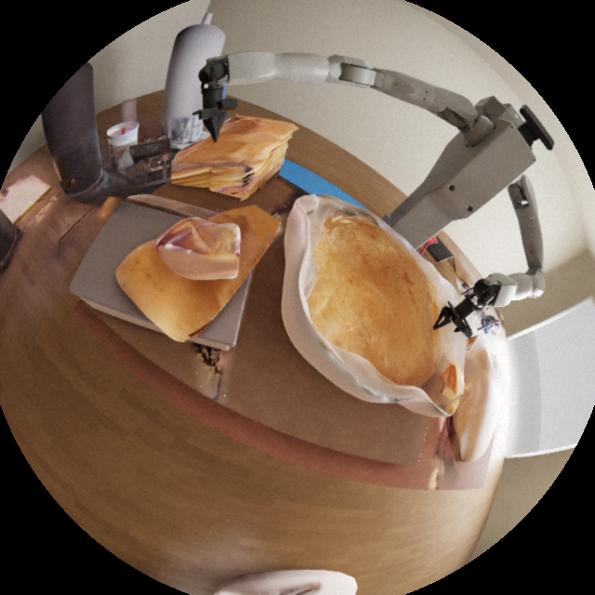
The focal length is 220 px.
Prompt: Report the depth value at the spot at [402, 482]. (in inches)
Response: Around 18.0 inches.

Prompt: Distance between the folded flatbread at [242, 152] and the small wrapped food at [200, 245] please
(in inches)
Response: Around 15.0 inches.

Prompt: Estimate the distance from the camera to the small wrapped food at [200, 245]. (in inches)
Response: Around 12.8 inches.

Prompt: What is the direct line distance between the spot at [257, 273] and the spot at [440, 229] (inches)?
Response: Around 33.1 inches.

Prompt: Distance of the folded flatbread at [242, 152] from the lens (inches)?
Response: Around 20.3 inches.

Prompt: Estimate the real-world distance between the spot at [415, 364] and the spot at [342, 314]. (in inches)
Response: Around 11.3 inches.

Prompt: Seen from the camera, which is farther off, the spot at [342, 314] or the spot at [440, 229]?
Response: The spot at [440, 229].

